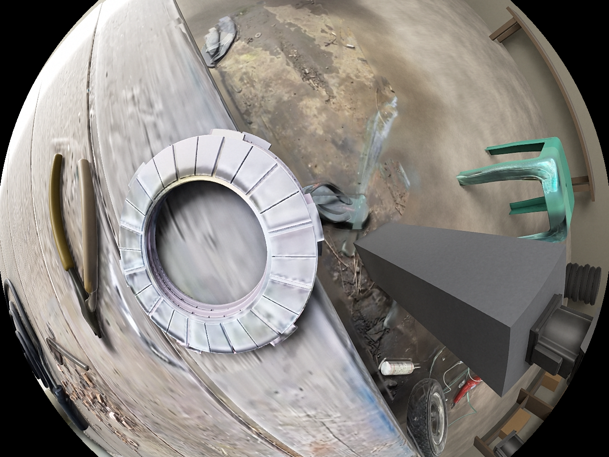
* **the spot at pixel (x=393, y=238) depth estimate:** 0.500 m
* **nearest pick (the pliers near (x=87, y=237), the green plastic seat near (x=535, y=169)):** The pliers
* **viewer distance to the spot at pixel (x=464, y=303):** 0.175 m
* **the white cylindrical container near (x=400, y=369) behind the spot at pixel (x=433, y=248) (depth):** 0.321 m
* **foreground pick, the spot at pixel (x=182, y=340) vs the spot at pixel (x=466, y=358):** The spot at pixel (x=182, y=340)
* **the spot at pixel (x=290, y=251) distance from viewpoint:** 0.076 m
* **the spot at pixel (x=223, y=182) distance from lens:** 0.075 m
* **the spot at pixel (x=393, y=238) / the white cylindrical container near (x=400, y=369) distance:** 0.576 m
